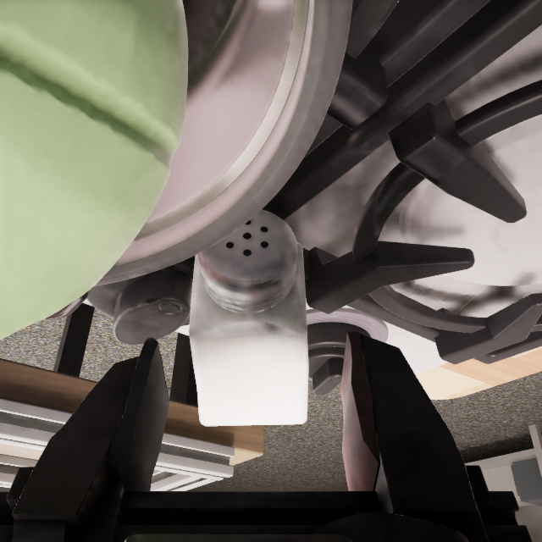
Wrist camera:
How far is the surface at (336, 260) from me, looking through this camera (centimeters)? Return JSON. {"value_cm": 15.7}
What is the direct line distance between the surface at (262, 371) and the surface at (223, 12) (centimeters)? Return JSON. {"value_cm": 9.2}
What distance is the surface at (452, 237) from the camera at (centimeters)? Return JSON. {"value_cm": 15.3}
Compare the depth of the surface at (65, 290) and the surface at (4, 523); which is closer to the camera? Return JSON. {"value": "surface at (65, 290)"}
